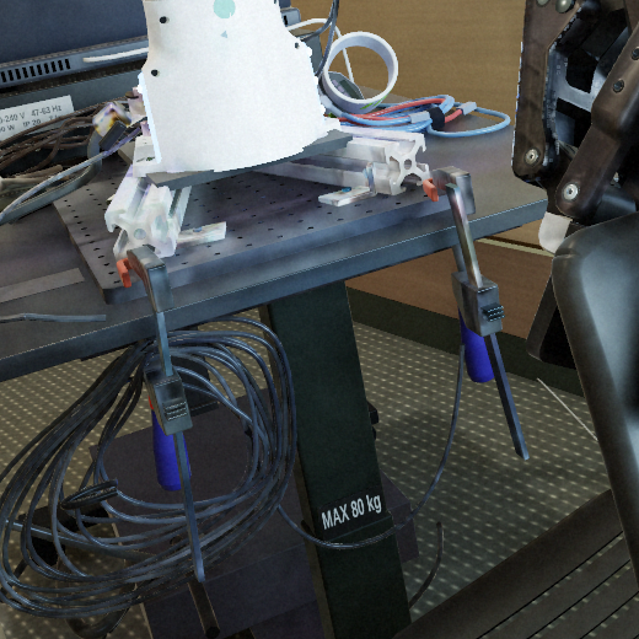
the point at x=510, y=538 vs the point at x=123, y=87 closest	the point at x=123, y=87
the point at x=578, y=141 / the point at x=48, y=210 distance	86.1cm
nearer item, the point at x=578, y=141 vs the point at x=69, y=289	the point at x=578, y=141
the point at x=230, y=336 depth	77.5cm
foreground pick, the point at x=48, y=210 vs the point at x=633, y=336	the point at x=633, y=336
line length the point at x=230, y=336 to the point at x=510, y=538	95.8cm
